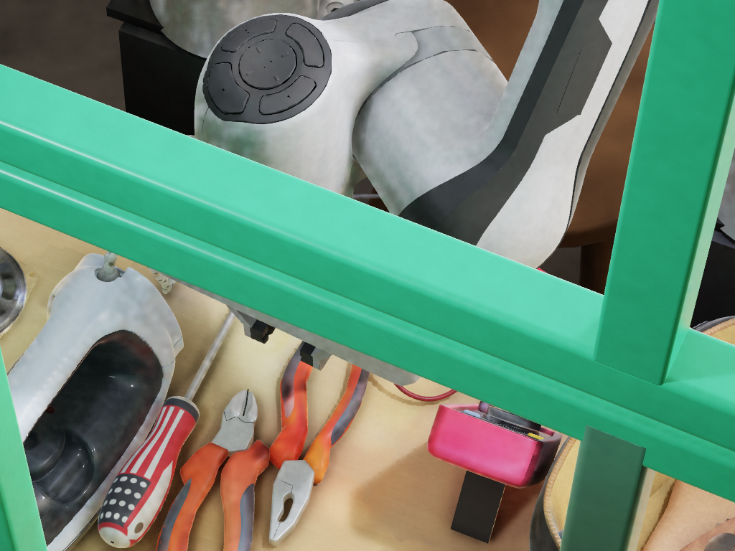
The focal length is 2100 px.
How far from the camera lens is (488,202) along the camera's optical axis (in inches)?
43.91

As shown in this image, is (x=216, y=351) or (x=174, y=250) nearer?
(x=174, y=250)

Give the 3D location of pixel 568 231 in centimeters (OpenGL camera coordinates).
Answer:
(18.5, 4.0, -192.9)

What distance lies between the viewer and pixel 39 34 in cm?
268.0

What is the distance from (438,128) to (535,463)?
0.886 feet

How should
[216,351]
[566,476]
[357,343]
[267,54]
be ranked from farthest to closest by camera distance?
[216,351], [566,476], [267,54], [357,343]

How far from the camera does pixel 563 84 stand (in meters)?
1.078

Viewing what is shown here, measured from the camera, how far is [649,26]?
108.8 centimetres

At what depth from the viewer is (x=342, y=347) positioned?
1296mm

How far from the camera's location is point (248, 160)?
553 millimetres

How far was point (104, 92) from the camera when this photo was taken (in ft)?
8.621

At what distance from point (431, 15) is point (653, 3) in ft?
0.506

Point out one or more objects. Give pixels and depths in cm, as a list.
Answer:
- orange side cutters (240,512): 138.9 cm
- orange combination pliers (291,446): 141.9 cm
- red multimeter (525,454): 130.7 cm

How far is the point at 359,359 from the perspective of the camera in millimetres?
1297

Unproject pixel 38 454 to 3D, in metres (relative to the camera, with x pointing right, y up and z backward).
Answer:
(-0.214, -0.116, -1.367)

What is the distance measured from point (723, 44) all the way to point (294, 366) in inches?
41.43

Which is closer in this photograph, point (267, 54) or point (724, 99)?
point (724, 99)

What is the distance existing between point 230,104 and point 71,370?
296 mm
